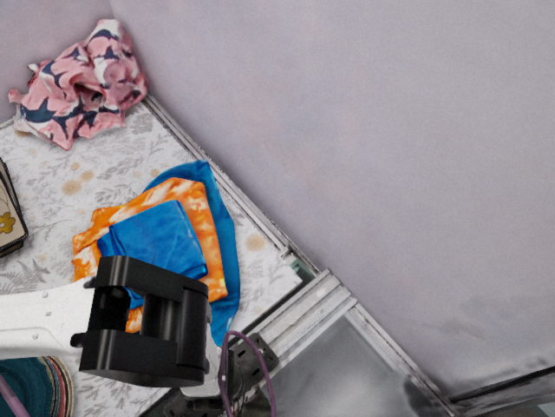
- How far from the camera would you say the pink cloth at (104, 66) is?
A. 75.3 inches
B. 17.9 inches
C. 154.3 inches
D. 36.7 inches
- D.
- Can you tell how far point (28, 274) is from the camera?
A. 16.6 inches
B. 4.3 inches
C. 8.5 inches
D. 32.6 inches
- D.
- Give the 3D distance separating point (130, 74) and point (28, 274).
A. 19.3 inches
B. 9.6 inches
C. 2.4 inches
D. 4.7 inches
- A.
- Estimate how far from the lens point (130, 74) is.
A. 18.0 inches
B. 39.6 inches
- B.
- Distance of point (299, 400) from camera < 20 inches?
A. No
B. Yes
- A.
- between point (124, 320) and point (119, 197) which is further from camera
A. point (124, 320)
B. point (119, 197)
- B.
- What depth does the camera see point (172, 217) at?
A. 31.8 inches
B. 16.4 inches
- A.
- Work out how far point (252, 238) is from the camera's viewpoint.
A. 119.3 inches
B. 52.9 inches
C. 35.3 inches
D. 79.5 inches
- C.
